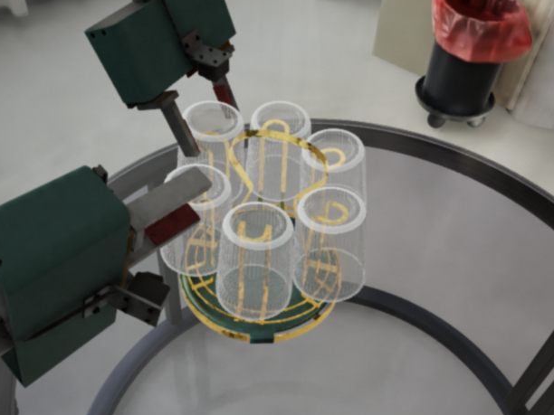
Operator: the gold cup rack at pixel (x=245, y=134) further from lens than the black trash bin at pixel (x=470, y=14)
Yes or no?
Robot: no
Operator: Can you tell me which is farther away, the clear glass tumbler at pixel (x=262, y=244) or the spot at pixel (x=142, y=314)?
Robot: the clear glass tumbler at pixel (x=262, y=244)
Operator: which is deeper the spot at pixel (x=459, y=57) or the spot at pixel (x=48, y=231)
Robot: the spot at pixel (x=459, y=57)
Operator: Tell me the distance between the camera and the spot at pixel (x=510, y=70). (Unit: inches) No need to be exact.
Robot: about 66 inches
